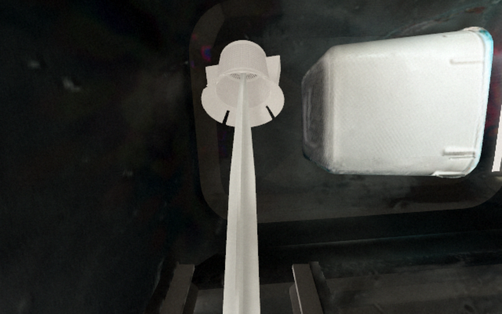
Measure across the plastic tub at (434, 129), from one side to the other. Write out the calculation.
True span ≈ 11.0 cm
Edges: (397, 38), (397, 175)
Span in pixels = 175 - 38 = 137 px
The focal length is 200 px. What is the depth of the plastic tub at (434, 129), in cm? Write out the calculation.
Depth = focal length · true span / span in pixels = 200 · 11.0 / 137 = 16.1 cm
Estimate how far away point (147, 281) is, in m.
0.156
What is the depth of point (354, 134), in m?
0.169
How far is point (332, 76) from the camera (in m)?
0.167
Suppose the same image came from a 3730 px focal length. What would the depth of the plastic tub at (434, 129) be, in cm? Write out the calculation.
Depth = focal length · true span / span in pixels = 3730 · 11.0 / 137 = 299.5 cm
